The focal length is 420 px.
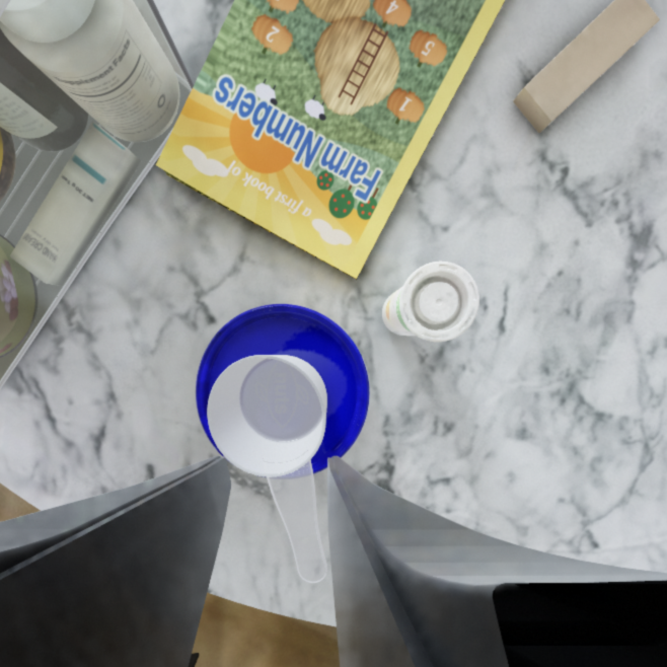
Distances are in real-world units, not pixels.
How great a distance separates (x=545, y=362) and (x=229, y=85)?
25.0 cm

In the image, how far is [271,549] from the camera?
268 millimetres

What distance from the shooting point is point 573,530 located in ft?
0.892

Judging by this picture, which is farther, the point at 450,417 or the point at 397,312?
the point at 450,417

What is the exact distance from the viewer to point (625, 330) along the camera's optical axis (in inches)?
10.81

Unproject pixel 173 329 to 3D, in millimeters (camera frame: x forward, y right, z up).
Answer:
(270, -104, -1)

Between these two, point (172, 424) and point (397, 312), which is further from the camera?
point (172, 424)

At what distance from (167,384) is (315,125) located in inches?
7.17

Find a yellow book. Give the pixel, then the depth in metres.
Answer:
(421, 2), 0.267 metres

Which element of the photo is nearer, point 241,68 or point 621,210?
point 241,68

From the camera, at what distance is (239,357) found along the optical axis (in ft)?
0.672

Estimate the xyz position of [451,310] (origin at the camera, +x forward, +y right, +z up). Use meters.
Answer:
(0.188, 0.051, 0.007)

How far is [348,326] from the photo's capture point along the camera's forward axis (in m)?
0.272

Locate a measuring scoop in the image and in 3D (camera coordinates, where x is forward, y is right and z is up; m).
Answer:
(264,392), at (0.203, -0.035, -0.031)

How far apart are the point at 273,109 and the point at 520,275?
0.582 ft

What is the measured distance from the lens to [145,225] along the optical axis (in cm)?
27.1

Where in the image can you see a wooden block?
(594, 40)

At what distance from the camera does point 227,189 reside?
0.256 metres

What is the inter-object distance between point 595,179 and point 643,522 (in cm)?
22.4

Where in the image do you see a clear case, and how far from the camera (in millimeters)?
(70, 58), 180 millimeters

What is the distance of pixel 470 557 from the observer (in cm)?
3.1
